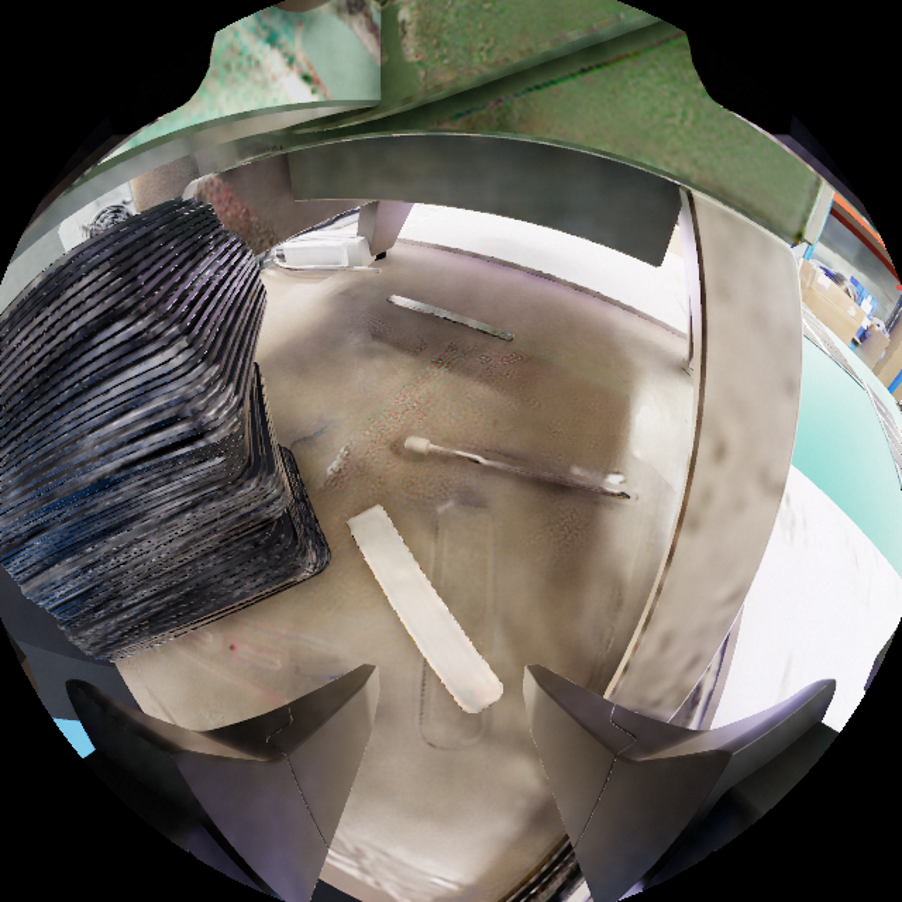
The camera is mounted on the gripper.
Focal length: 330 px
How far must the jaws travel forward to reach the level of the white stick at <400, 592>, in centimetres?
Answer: About 3.8 cm, forward only.
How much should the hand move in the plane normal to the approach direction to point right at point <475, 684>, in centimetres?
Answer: Move 0.9 cm right and 1.5 cm down.
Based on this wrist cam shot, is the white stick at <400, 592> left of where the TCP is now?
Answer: yes
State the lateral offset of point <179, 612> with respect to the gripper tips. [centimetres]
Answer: Looks like 10.7 cm left.
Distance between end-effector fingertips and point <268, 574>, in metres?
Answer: The fingertips are 0.075 m from point <268, 574>.
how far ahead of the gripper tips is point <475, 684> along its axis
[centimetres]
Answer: That'd be 2.1 cm.
